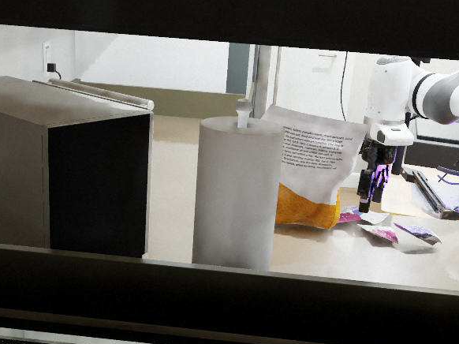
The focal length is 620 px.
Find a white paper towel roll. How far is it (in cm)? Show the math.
Pixel: (236, 143)
Endpoints: (196, 178), (278, 186)
Apparent size = sqrt((278 - 196)^2 + (186 - 178)^2) = 82 px
Actual size: about 12.8 cm
Distance from the camera = focal length * actual size / apparent size = 620 * 12.8 / 82 = 96.8 cm
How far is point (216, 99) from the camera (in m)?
2.34
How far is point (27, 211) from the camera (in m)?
1.01
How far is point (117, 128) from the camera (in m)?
1.03
